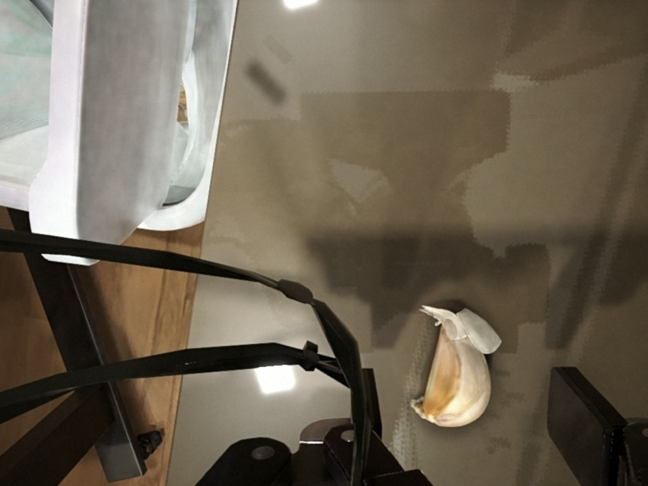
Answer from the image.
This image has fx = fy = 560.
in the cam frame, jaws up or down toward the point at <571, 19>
up
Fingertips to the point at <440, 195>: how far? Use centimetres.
6.2 centimetres
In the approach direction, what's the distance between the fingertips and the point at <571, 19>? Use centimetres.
2.4 centimetres
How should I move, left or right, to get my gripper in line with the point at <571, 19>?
right
